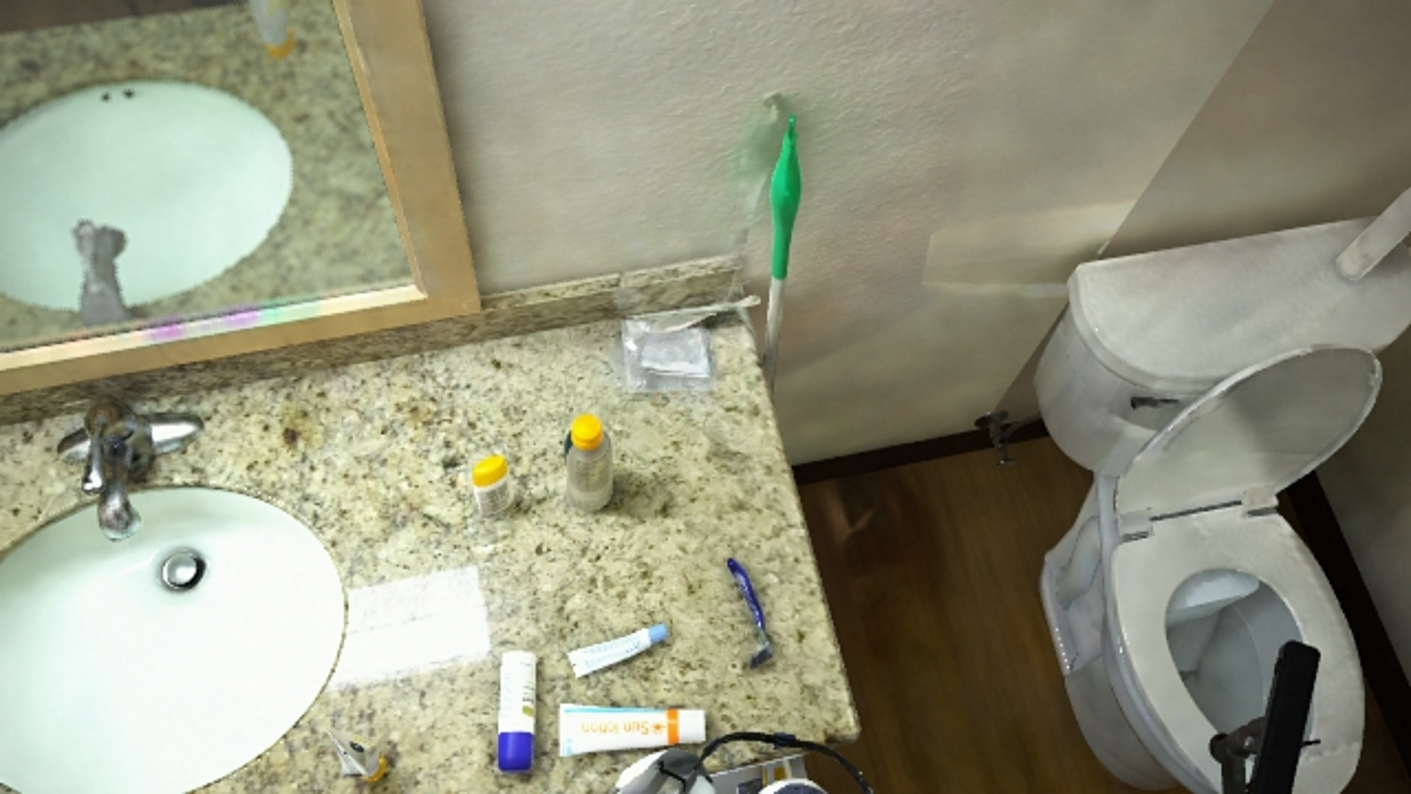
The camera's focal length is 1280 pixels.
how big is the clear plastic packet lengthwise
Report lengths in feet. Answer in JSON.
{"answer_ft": 0.3}
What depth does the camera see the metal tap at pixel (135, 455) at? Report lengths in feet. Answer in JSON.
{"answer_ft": 4.7}
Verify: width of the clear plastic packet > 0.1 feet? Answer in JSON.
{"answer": true}
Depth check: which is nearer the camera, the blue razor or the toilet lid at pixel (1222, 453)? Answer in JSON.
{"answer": "blue razor"}
